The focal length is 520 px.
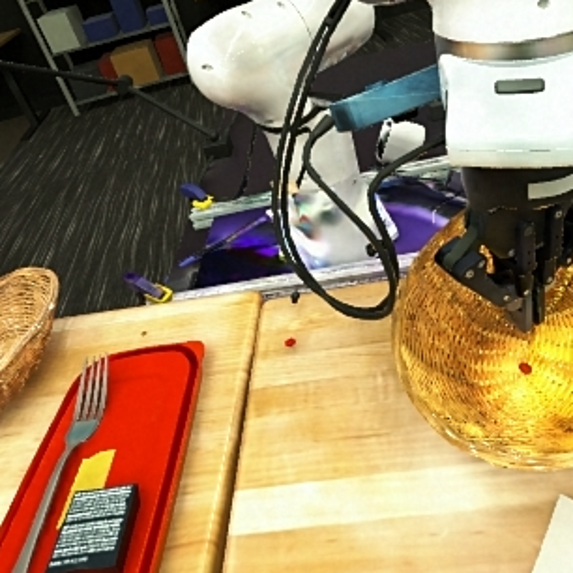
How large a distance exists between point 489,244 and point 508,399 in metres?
0.116

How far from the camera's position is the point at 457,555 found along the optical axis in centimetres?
32.3

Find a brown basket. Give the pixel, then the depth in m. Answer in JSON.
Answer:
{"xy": [6, 369], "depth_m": 0.469}

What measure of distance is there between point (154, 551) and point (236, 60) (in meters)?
0.429

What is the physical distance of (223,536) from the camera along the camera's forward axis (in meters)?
0.383

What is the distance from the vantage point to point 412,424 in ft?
1.262

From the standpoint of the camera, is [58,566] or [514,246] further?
[58,566]

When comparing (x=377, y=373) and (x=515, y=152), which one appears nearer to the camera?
(x=515, y=152)

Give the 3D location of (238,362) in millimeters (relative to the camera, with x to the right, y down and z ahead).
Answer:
(-38, 58, 470)

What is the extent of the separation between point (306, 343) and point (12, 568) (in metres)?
0.236

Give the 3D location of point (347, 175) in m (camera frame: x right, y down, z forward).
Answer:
(0.083, -0.152, 0.687)

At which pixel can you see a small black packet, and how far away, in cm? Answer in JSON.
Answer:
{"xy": [96, 542], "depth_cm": 36.0}

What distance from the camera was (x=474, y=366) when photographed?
39.8 cm

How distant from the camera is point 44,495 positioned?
0.402 m

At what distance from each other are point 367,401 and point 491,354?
0.099 m

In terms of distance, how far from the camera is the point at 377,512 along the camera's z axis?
35.2 centimetres

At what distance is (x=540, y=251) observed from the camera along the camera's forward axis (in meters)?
0.342

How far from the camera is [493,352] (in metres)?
0.401

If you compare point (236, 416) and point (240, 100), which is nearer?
point (236, 416)
